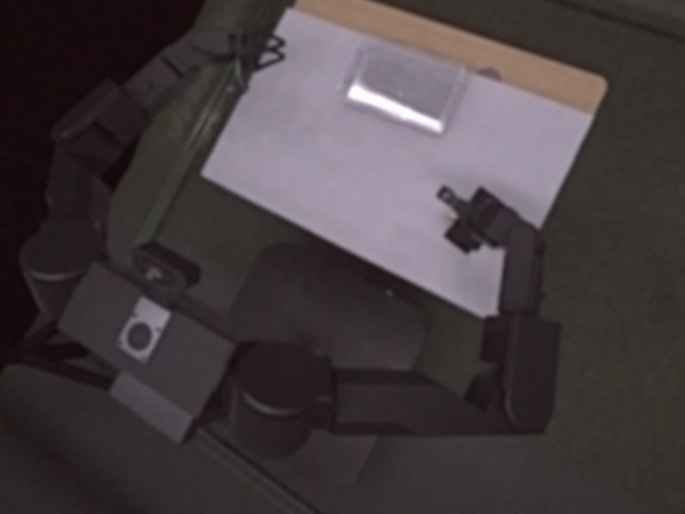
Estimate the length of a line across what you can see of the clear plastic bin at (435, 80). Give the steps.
Real span ≈ 17.1 cm
Edge pixels: (389, 119), (414, 47)
Apparent span = sqrt((414 - 389)^2 + (119 - 47)^2) = 76 px
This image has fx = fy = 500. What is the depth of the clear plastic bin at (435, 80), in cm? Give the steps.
Distance from the camera = focal length * real span / apparent span = 500 * 17.1 / 76 = 112.5 cm
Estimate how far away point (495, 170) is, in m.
1.135
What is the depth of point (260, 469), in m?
1.773
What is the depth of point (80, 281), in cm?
75.2
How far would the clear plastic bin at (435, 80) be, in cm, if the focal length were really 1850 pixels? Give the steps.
Distance from the camera = focal length * real span / apparent span = 1850 * 17.1 / 76 = 416.3 cm
